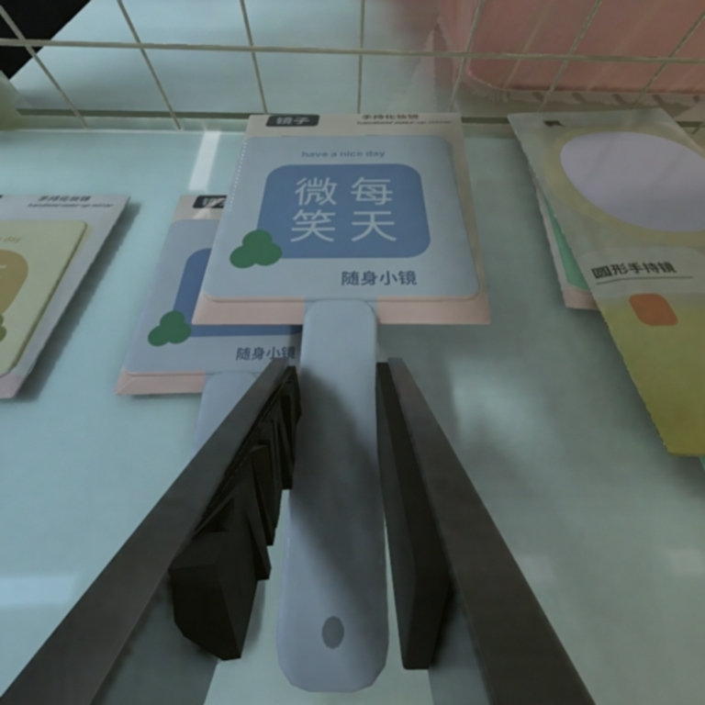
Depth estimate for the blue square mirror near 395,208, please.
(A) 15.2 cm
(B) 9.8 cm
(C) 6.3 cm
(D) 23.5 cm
B

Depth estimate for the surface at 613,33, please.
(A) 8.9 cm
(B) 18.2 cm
B

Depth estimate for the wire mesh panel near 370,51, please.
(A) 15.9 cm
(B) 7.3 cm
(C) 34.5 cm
A

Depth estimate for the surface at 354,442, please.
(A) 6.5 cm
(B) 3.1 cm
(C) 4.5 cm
A

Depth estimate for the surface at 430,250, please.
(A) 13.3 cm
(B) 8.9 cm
B

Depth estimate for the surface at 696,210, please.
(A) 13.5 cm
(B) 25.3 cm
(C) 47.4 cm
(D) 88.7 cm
A

